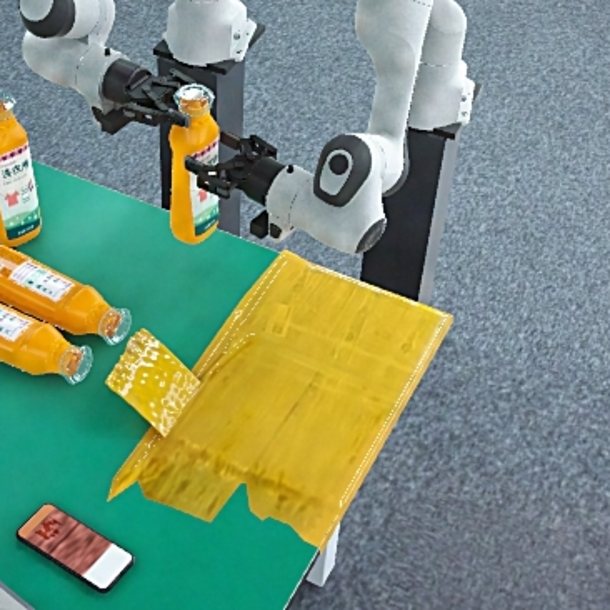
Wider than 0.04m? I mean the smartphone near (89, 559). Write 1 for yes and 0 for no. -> 1
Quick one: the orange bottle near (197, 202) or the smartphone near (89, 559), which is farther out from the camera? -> The orange bottle
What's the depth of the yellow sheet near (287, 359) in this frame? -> 1.85m
